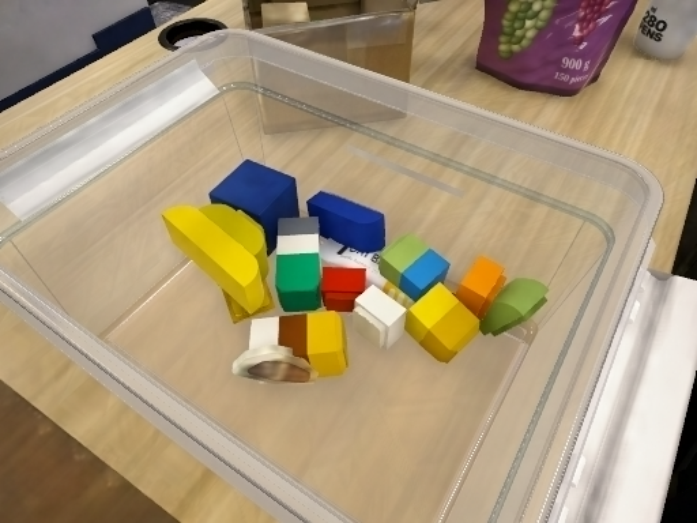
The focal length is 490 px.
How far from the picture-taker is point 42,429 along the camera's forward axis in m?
0.46

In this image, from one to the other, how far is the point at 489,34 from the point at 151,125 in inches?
16.01

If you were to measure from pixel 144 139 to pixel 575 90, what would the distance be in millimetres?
470

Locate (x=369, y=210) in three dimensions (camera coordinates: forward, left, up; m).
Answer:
(0.386, -0.017, 0.040)

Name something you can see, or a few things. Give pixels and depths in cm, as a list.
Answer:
- red block (338, 279): 35.7 cm
- blue-green block (413, 263): 35.8 cm
- long blue block (338, 221): 39.0 cm
- green toy block (511, 301): 32.7 cm
- green white grey block (293, 277): 35.9 cm
- long yellow block (242, 256): 33.0 cm

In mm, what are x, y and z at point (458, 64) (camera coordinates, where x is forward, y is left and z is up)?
(616, -137, 246)

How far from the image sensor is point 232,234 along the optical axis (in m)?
0.34

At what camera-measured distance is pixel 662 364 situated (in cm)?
22.0

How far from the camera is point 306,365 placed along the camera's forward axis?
0.32m

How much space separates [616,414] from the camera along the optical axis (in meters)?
0.21

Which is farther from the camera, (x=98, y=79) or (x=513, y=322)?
(x=98, y=79)

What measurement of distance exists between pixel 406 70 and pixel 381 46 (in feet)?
0.12

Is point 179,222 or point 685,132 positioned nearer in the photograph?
point 179,222

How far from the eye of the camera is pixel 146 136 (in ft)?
1.07

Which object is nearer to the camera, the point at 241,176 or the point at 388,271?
the point at 388,271

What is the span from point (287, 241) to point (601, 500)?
0.861 feet

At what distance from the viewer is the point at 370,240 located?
386mm

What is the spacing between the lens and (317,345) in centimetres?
31.8
